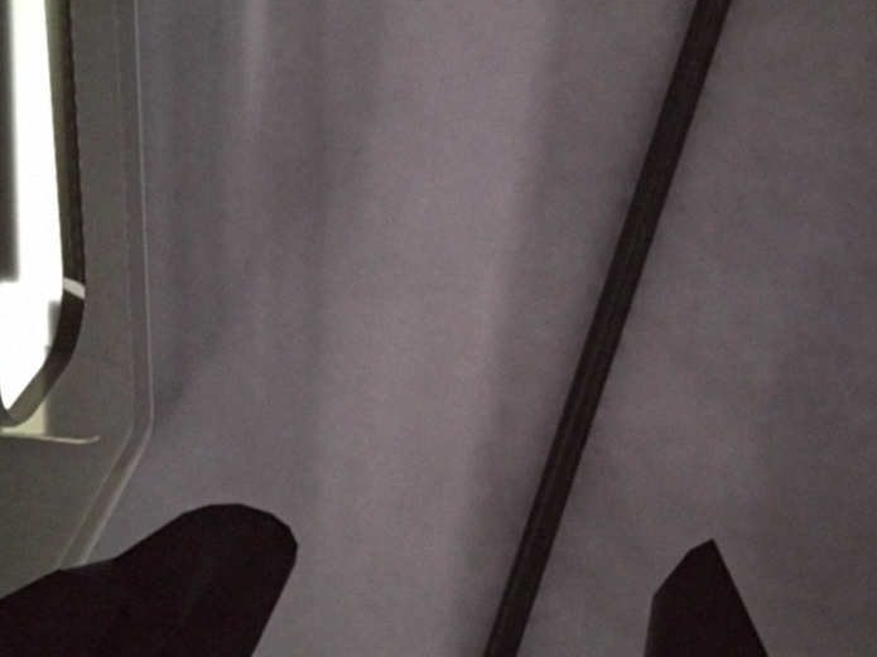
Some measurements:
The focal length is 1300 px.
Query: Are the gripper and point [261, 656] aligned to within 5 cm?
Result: no
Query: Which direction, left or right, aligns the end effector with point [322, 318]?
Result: Left for point [322, 318].
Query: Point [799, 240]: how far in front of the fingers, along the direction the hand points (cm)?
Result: Around 7.3 cm to go.
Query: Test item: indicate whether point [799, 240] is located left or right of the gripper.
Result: Should be right.
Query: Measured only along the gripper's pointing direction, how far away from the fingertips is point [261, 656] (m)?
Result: 0.048 m from the fingertips.
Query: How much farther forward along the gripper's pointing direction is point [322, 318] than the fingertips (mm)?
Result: About 69 mm, forward only.
